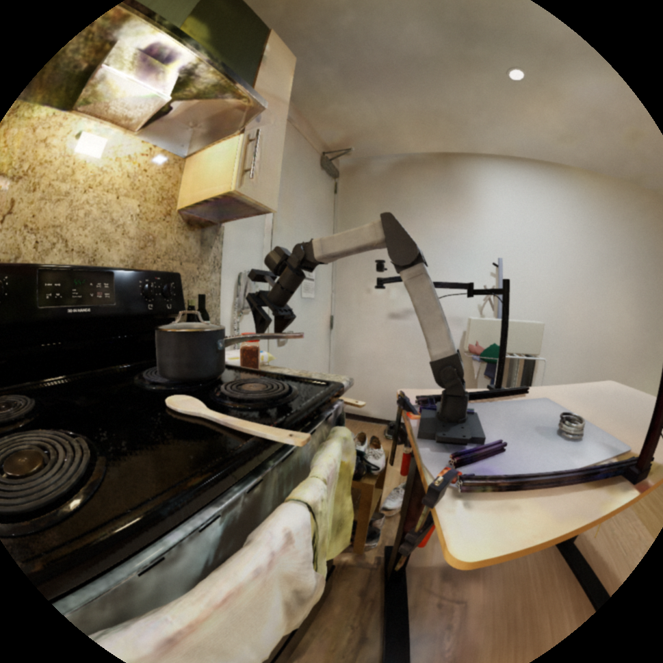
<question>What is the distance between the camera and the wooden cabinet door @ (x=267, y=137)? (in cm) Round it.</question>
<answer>78 centimeters</answer>
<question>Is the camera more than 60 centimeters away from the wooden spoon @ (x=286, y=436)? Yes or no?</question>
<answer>no</answer>
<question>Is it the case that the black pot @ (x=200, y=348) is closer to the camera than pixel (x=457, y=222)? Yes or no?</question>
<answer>yes</answer>
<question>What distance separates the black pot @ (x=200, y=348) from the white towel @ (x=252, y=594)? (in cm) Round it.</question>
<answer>47 centimeters</answer>
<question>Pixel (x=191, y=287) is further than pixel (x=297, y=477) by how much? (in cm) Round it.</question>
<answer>53 centimeters</answer>
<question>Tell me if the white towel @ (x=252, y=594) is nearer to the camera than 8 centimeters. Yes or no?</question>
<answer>no</answer>
